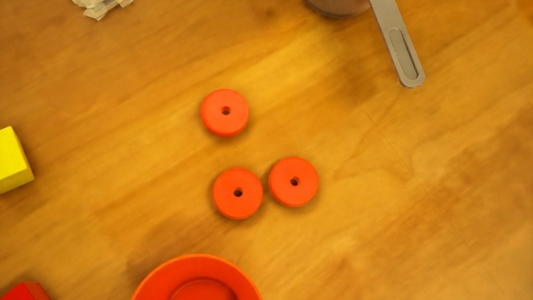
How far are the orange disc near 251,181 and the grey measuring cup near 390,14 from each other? about 15.9 cm
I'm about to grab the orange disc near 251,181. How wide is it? about 3.7 cm
